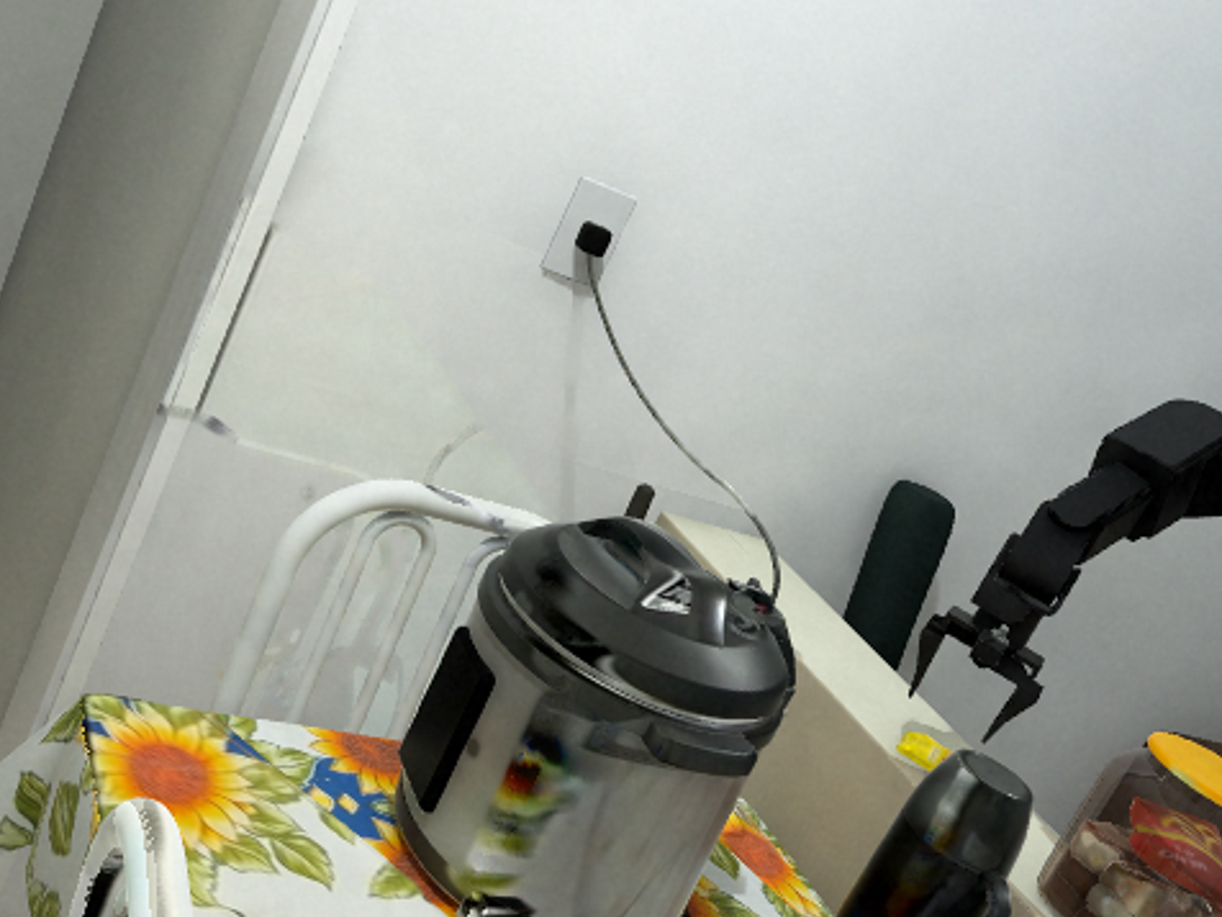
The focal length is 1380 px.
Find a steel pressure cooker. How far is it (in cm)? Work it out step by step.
Pixel: (504, 823)
Opposite edges: (418, 708), (713, 847)
Apparent span = sqrt((713 - 418)**2 + (847 - 708)**2) = 326 px
Real span ~ 27.2 cm
Distance from the camera = focal length * real span / apparent span = 1380 * 27.2 / 326 = 115.1 cm
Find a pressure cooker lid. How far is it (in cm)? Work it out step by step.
Pixel: (661, 615)
Opposite edges: (511, 539), (785, 688)
Apparent span = sqrt((785 - 511)**2 + (688 - 539)**2) = 312 px
Real span ~ 26.0 cm
Distance from the camera = focal length * real span / apparent span = 1380 * 26.0 / 312 = 115.0 cm
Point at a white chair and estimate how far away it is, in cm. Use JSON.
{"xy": [424, 499], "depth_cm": 140.0}
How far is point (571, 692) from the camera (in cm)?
106.9
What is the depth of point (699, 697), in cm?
107.3
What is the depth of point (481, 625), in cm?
114.8
